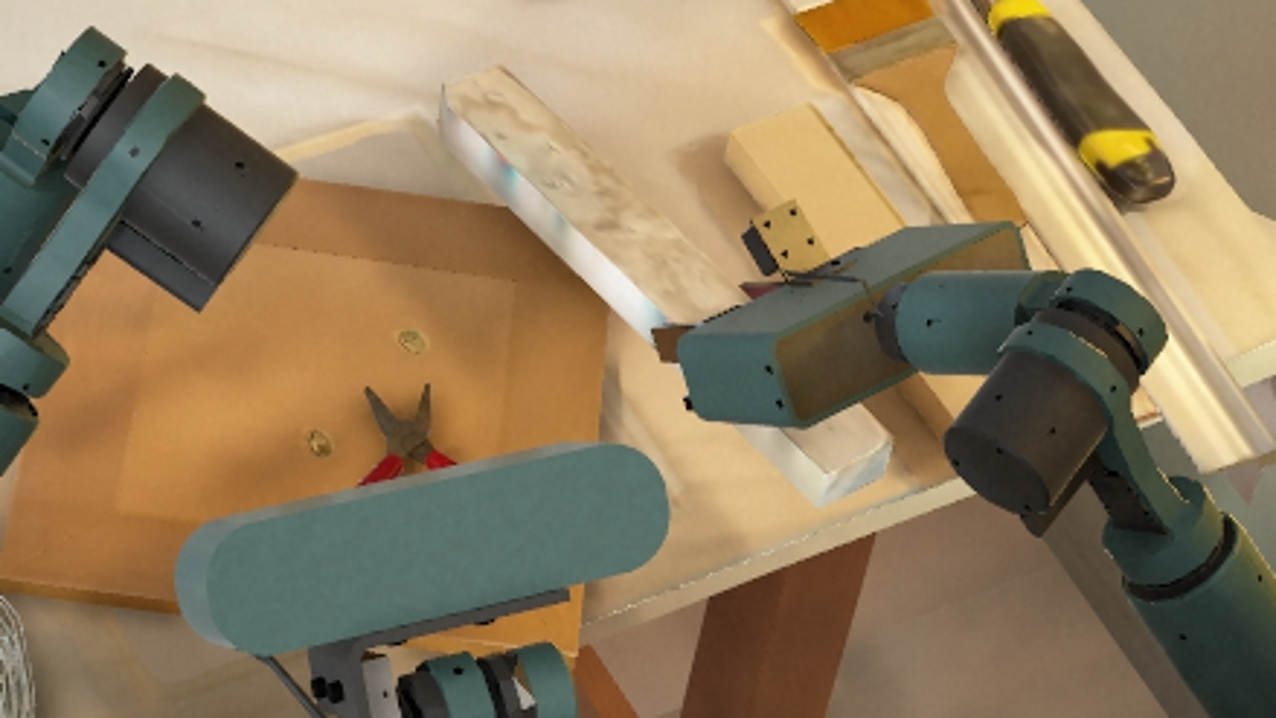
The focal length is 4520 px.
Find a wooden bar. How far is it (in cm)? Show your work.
Pixel: (623, 225)
Opposite edges: (548, 243), (618, 171)
Apparent size = sqrt((618 - 548)**2 + (243 - 171)**2) = 100 px
Real size ~ 5.0 cm
Distance = focal length * real size / apparent size = 4520 * 5.0 / 100 = 226.0 cm
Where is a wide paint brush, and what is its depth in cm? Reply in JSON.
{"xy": [858, 33], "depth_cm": 236.6}
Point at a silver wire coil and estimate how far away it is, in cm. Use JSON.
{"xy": [18, 658], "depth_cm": 201.8}
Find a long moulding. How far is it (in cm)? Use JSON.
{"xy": [1012, 129], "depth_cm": 233.7}
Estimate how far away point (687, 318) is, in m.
2.15
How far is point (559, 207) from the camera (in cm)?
218.7
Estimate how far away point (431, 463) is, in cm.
212.0
